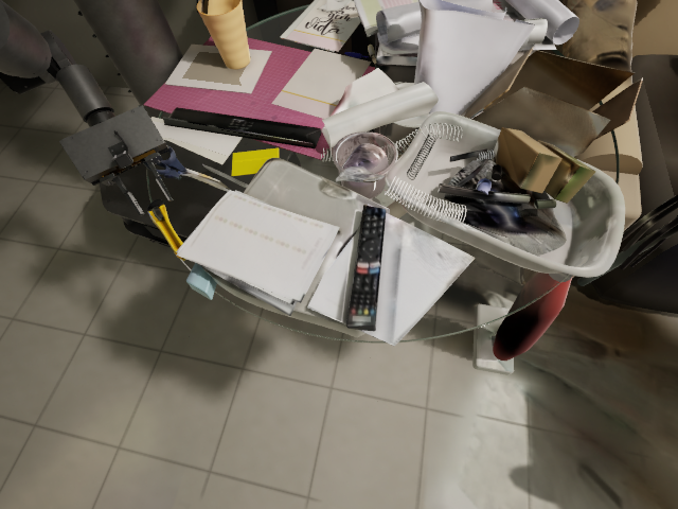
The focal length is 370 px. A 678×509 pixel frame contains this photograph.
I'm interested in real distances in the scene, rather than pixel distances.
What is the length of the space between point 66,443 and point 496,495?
4.389 ft

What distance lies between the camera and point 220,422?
1.20 metres

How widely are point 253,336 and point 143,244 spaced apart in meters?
0.65

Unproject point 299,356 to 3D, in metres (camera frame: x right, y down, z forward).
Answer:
(-0.137, 0.354, 1.285)

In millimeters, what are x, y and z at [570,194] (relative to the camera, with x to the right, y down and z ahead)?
(358, -92, 574)

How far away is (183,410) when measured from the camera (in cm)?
122.3

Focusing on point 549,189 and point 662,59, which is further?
point 662,59

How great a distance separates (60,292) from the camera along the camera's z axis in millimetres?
1461

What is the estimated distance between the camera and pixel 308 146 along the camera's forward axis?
0.74 meters

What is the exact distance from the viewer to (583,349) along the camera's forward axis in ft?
4.07

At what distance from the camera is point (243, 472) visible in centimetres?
112.8

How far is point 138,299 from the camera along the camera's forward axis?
1.43m

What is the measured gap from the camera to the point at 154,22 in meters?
0.82

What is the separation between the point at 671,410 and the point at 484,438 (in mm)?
580

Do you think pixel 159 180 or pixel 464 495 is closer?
pixel 159 180

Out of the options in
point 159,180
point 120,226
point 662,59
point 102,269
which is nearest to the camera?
point 159,180

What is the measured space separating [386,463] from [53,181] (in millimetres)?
1879
